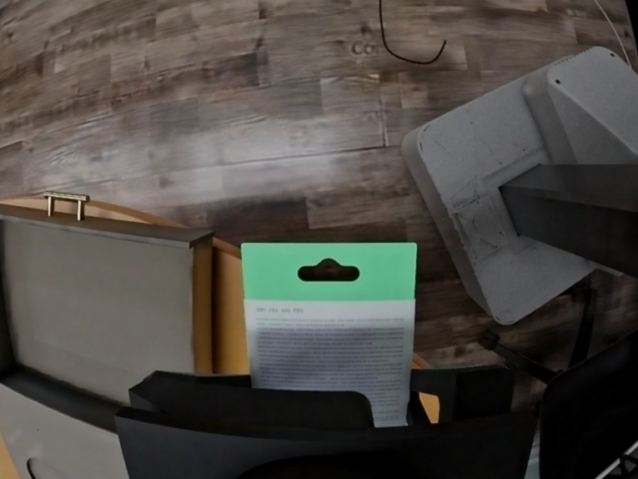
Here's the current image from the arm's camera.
Next, the distance between pixel column 388, row 42 and pixel column 75, row 31.
a: 168.8 cm b: 102.6 cm c: 277.7 cm d: 456.9 cm
Answer: b: 102.6 cm
Give the depth of pixel column 216, row 108 relative to the camera.
a: 25.7 cm b: 61.5 cm c: 39.8 cm d: 95.1 cm
Answer: d: 95.1 cm
Tell me if pixel column 388, row 42 is nearer to the camera than 39 cm.
a: No b: Yes
Answer: a: No
i need the depth for pixel column 75, row 31
a: 199.4 cm b: 91.9 cm
Answer: b: 91.9 cm
Which of pixel column 55, row 315 and pixel column 524, row 27 is the camera farther from?
a: pixel column 524, row 27 b: pixel column 55, row 315
Answer: a: pixel column 524, row 27
Depth to pixel column 218, row 332, please.
a: 26.4 cm b: 41.3 cm
Answer: a: 26.4 cm
From where this photo was taken, how far away is pixel column 547, row 205?
a: 13.7 cm b: 21.6 cm c: 34.1 cm d: 53.7 cm
Answer: d: 53.7 cm
